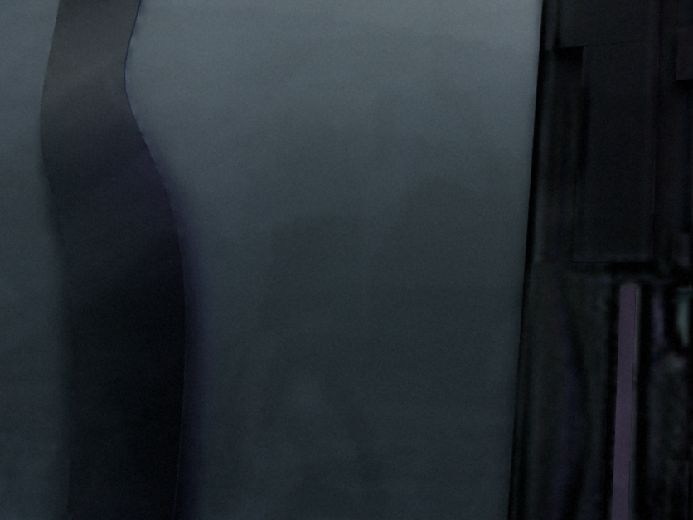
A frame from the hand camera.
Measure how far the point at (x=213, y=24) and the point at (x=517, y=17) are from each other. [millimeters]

42

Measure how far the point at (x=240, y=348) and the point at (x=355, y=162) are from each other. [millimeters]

27

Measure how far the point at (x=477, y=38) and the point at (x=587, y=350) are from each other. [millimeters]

40

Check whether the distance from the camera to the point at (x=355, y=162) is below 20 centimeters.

Yes.

